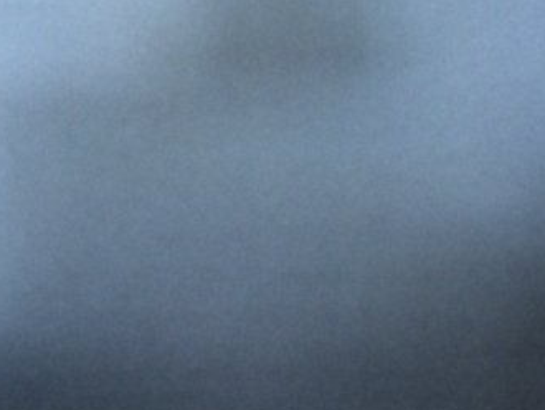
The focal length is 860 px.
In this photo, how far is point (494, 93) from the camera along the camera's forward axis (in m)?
0.06

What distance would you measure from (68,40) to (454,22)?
0.03 m

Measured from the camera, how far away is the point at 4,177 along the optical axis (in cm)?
6.2

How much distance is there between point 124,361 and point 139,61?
2.8cm

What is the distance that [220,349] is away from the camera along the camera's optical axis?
0.241 ft

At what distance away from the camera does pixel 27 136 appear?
6.0 centimetres

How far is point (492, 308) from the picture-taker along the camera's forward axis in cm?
7.2

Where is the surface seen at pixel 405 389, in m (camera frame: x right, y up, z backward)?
(0.012, -0.017, -0.078)

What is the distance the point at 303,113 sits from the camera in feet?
0.20

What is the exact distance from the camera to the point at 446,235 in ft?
0.22

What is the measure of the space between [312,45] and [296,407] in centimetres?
3.5

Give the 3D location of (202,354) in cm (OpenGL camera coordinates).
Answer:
(-0.6, -1.3, -7.4)

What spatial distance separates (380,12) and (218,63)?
1.1 cm

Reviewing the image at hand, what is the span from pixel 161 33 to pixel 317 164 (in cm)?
1.5

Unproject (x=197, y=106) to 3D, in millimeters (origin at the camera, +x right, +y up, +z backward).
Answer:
(-5, 7, -60)

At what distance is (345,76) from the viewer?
2.34 inches

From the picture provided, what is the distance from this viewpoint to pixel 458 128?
6.2cm
